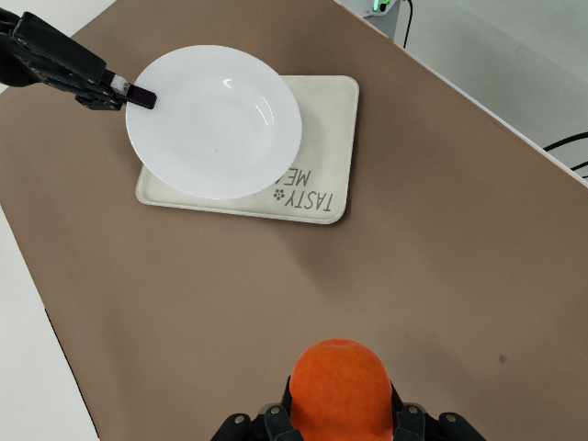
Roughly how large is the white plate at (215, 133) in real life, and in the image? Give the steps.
Real size ≈ 22.5 cm
Edges: (214, 45), (214, 199)
Size in pixels = 199 − 45 = 154 px
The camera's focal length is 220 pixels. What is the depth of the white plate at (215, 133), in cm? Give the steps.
Distance from the camera = focal length × real size / size in pixels = 220 × 22.5 / 154 = 32.1 cm
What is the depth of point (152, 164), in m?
0.278
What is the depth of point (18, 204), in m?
0.446
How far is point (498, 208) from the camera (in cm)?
32.1
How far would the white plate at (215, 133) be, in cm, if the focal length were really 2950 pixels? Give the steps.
Distance from the camera = focal length × real size / size in pixels = 2950 × 22.5 / 154 = 431.0 cm
